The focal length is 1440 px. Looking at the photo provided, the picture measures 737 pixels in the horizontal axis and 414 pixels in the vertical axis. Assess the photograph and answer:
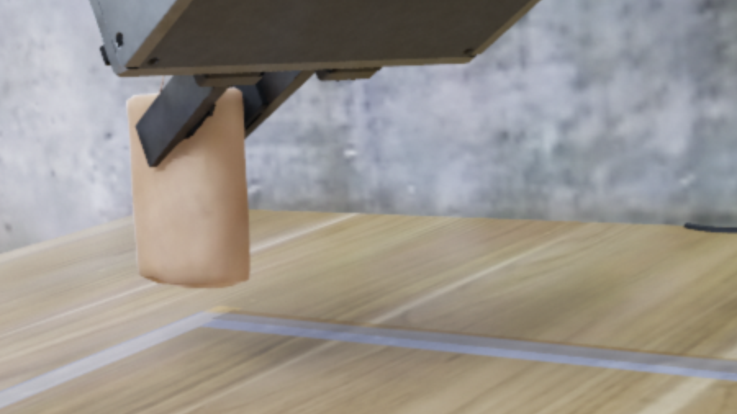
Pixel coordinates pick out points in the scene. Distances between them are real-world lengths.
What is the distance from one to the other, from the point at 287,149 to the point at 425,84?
123 mm

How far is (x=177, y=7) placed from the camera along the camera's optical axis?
454 millimetres

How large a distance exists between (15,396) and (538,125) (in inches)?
14.15

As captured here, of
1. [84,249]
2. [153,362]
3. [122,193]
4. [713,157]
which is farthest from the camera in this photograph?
[122,193]

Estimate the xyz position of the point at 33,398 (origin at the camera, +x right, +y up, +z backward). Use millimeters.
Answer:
(-139, -79, -599)

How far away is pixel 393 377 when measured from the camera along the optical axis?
22.64 inches

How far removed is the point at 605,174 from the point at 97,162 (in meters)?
0.421

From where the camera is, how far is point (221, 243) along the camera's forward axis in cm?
58.2

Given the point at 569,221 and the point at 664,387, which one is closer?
the point at 664,387

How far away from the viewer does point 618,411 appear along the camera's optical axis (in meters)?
0.508

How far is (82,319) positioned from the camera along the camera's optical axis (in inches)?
28.46

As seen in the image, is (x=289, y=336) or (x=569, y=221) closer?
(x=289, y=336)

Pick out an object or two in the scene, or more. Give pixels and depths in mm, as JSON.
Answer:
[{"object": "beige rounded block", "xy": [190, 246], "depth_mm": 585}]

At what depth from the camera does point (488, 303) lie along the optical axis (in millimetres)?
671

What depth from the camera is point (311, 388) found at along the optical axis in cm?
57.2

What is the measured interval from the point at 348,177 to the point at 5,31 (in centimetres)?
33.8

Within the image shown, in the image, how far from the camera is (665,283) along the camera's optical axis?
0.672 metres

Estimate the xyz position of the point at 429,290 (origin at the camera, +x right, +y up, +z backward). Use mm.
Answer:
(30, -41, -707)
